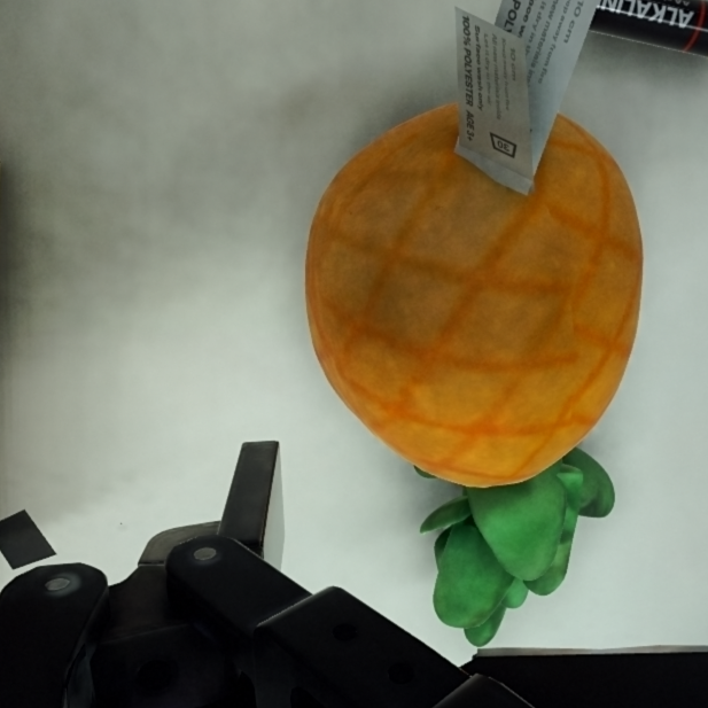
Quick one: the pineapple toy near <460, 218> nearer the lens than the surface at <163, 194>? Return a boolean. true
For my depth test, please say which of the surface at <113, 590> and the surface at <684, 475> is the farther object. the surface at <684, 475>
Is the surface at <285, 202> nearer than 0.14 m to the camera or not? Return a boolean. false
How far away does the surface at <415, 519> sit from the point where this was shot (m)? roughly 0.294 m
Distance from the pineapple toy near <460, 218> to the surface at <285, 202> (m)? roughly 0.091 m
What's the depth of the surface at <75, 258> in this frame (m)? roughly 0.265 m
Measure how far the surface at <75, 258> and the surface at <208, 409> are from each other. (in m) roughly 0.065 m
